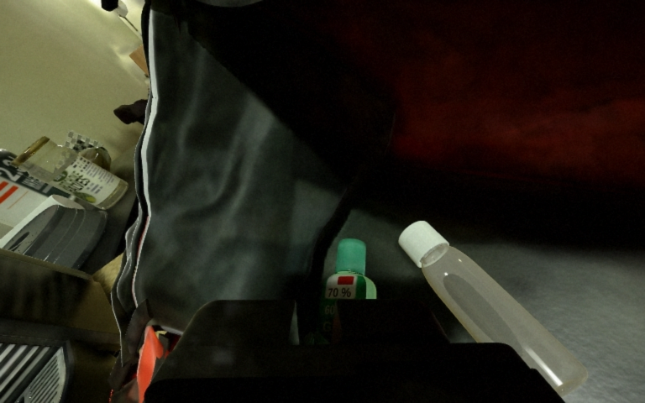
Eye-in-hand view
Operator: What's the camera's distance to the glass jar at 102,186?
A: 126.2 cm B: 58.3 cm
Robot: B
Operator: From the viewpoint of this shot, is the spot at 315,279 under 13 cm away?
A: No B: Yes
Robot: A
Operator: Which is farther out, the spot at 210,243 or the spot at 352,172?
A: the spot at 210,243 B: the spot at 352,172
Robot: B
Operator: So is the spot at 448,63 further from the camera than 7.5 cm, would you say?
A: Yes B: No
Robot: A
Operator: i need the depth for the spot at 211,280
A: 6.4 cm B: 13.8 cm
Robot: B
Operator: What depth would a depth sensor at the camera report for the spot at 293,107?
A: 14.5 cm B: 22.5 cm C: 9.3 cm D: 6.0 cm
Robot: A
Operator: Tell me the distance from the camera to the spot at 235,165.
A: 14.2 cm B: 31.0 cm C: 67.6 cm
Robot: A
